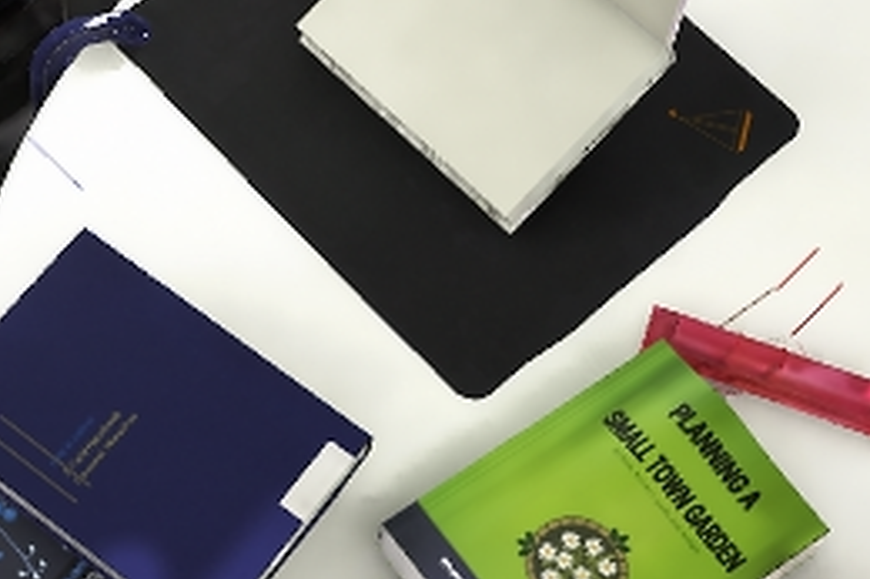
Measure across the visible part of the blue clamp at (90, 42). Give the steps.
Physical size ≈ 10.3 cm
Edge pixels: (30, 84), (133, 13)
Size in pixels = √((133 − 30)² + (84 − 13)²) = 125 px
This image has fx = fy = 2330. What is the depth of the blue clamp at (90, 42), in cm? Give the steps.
Distance from the camera = focal length × physical size ÷ size in pixels = 2330 × 10.3 ÷ 125 = 192.0 cm
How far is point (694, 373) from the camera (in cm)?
167.4
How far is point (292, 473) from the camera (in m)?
1.59
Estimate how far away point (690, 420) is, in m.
1.65
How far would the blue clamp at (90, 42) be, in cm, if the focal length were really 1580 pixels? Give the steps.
Distance from the camera = focal length × physical size ÷ size in pixels = 1580 × 10.3 ÷ 125 = 130.2 cm
